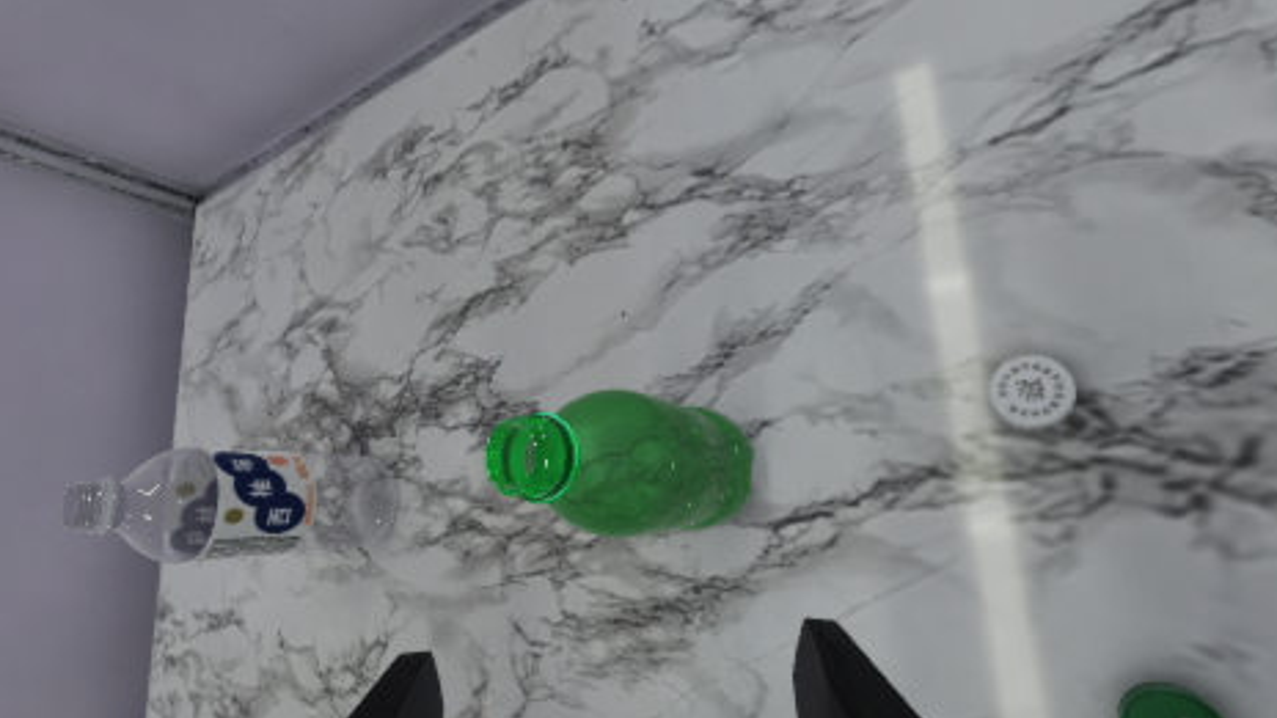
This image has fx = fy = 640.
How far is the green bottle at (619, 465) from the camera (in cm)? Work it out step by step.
True size ~ 5.9 cm
Edges: (619, 387), (619, 539)
Apparent size = 539 - 387 = 152 px
Depth = focal length * true size / apparent size = 640 * 5.9 / 152 = 24.8 cm
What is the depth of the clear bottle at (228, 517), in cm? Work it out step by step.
True size ~ 6.5 cm
Edges: (228, 451), (228, 557)
Apparent size = 557 - 451 = 106 px
Depth = focal length * true size / apparent size = 640 * 6.5 / 106 = 39.2 cm
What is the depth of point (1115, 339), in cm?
25.3
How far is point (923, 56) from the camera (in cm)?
31.2
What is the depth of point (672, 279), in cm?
37.5
